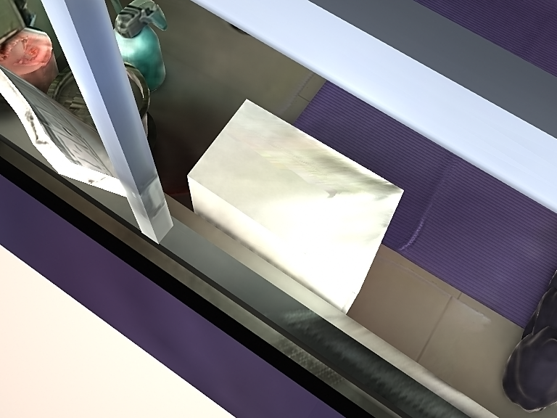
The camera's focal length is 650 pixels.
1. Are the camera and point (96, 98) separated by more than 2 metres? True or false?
false
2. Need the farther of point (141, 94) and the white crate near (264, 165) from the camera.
point (141, 94)
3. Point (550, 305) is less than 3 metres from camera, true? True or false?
true
